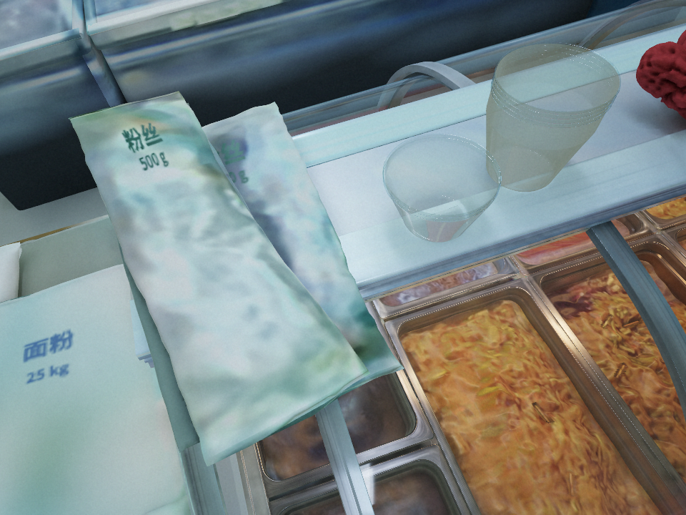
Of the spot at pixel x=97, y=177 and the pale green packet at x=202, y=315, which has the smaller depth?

pale green packet at x=202, y=315

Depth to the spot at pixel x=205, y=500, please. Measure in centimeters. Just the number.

45.1

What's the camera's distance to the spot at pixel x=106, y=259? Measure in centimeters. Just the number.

95.5

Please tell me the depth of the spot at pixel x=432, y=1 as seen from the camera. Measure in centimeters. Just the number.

211.4

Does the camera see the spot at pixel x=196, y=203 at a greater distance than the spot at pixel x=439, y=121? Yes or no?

No

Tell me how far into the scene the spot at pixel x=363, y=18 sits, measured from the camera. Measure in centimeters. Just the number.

205.2

